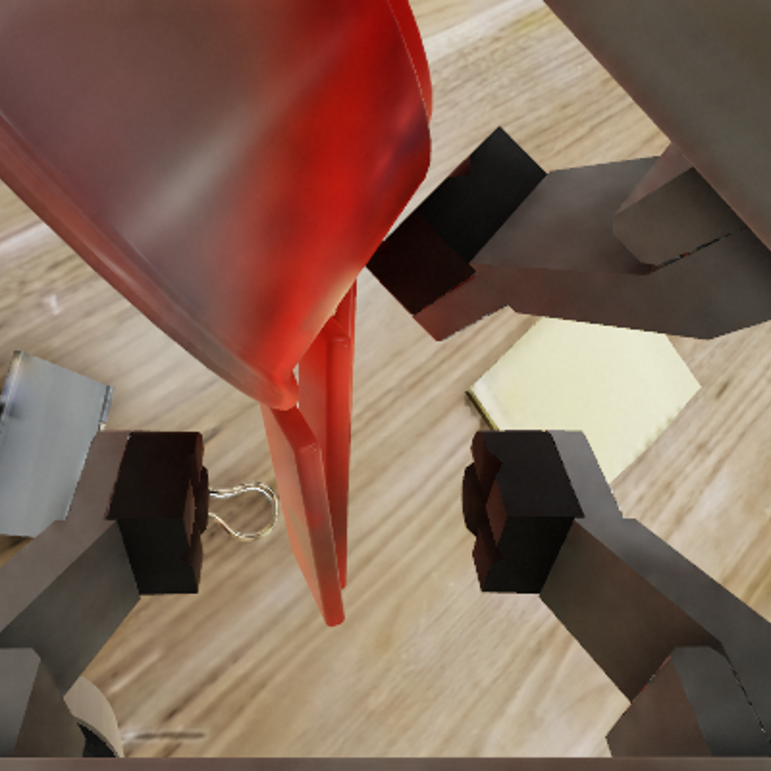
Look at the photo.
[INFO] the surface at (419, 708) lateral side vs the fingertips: Right
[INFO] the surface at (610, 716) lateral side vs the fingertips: Right
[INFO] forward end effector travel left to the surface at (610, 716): 4.0 cm
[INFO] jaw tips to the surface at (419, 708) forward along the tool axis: 3.1 cm
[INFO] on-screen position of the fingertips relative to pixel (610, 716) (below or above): Above
